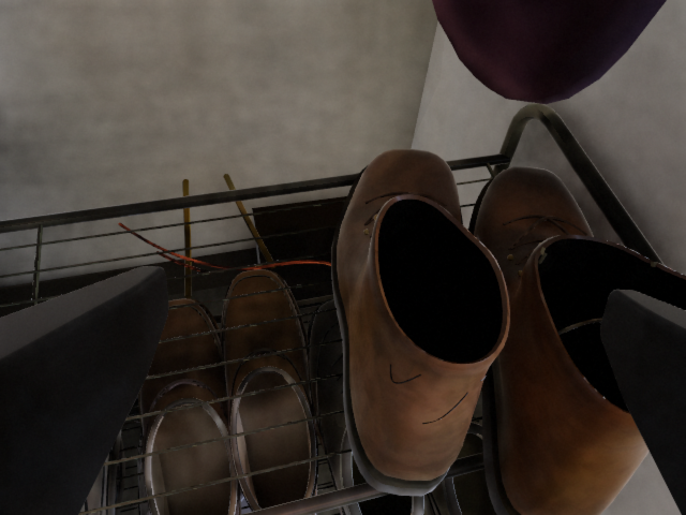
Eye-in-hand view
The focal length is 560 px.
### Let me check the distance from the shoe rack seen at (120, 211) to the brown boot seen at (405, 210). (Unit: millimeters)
298 millimeters

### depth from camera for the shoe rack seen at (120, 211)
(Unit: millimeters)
498 millimeters

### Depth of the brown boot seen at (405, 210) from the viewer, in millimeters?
312 millimeters

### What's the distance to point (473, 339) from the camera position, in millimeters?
334 millimeters

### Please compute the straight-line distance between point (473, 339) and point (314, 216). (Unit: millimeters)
610 millimeters

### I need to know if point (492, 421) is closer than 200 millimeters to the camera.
no

